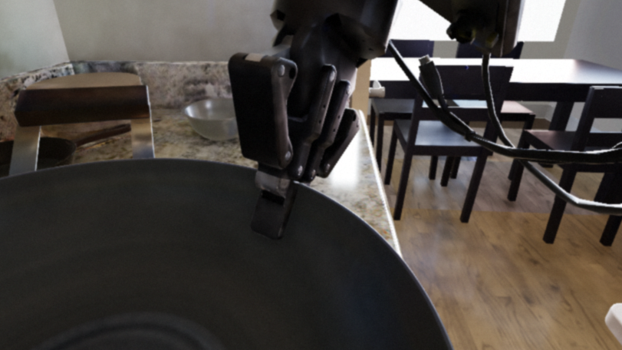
How far is the spot at (187, 288) from me, looking through this camera (cm)? Leave out the unit.
21.6
what depth is the spot at (380, 74) at
Measure in cm. Leave out the unit.
193.1
Which object lies further away from the lens, the spot at (470, 341) or the spot at (139, 245)?
spot at (470, 341)
Need depth of the spot at (498, 42) from the camera. Measure in cm. Leave out the unit.
22.0
How much greater is the camera distance to the spot at (567, 176) than to the spot at (353, 47) (cm)? Leave out the unit.
147.9
Find the distance between the spot at (498, 42) and the spot at (139, 245). Measure in cm. Leave out the unit.
26.2
Measure the spot at (380, 74) to the spot at (470, 341), straight line. Measure in cm. Leave out the unit.
131.5
Estimate the distance that separates the spot at (187, 288) and the spot at (567, 176). Measure in cm. Leave out the unit.
194.7
